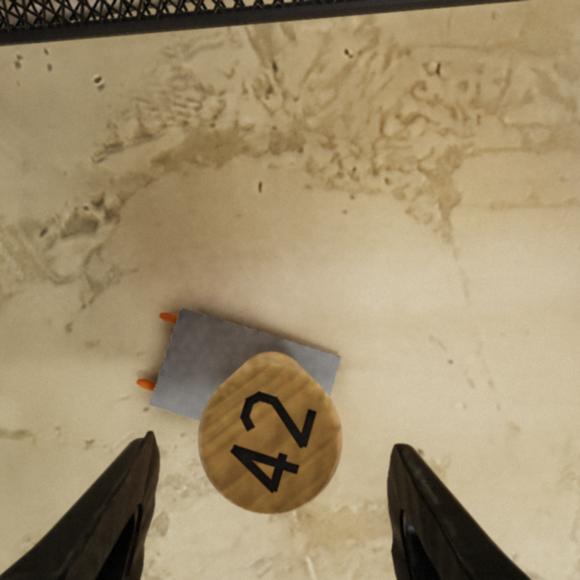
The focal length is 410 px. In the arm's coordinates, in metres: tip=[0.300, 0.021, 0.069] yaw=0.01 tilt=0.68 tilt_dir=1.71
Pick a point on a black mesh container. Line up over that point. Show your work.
Black mesh container: at (134, 24)
Where the gripper would land: (289, 419)
Error right in the picture ≈ -0.040 m
Error up in the picture ≈ 0.115 m
Picture right, in the arm's axes = (cos(yaw), sin(yaw)) = (cos(0.01), sin(0.01)) = (1.000, 0.010)
Picture up, in the arm's axes = (-sin(yaw), cos(yaw)) = (-0.010, 1.000)
Move = error right * picture right + error up * picture up = -0.040 * (1.000, 0.010) + 0.115 * (-0.010, 1.000) = (-0.041, 0.115) m
New position = tip + move = (0.300, 0.021) + (-0.041, 0.115) = (0.259, 0.136) m
Distance to move = sqrt((-0.041)^2 + 0.115^2) = 0.122 m
Already lined up (within 0.02 m)? 0.122 >= 0.02, so no
